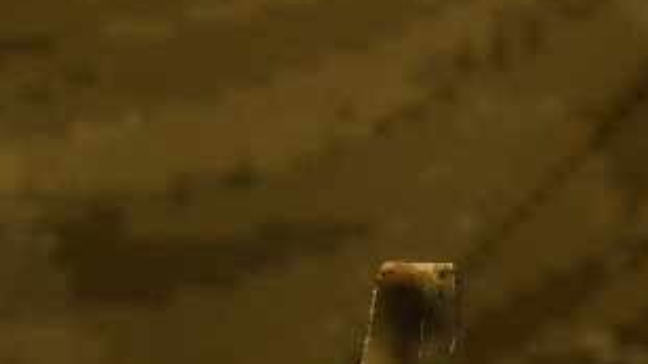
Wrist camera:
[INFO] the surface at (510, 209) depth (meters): 0.47
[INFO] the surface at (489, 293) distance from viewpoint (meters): 0.49
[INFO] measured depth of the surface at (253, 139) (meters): 0.46
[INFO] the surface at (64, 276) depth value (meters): 0.50
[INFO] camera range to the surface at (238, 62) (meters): 0.45
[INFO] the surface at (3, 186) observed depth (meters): 0.48
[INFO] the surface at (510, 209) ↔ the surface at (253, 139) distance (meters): 0.08
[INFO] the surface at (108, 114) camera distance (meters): 0.46
